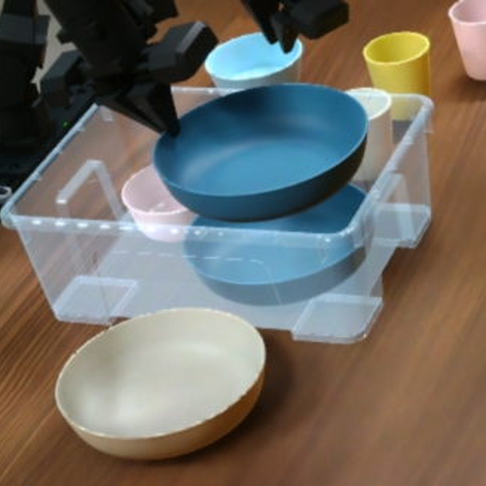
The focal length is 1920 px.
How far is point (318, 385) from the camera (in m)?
1.840
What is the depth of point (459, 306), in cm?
191.4
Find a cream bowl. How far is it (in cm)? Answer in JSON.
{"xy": [174, 405], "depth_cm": 184.0}
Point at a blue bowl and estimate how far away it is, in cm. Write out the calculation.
Pixel: (248, 174)
Opposite edges: (159, 174), (366, 133)
Apparent span = sqrt((366 - 159)**2 + (174 - 133)**2) = 211 px
Physical span ~ 19.6 cm
Depth = focal length * physical span / apparent span = 1920 * 19.6 / 211 = 178.4 cm
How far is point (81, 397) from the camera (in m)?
1.851
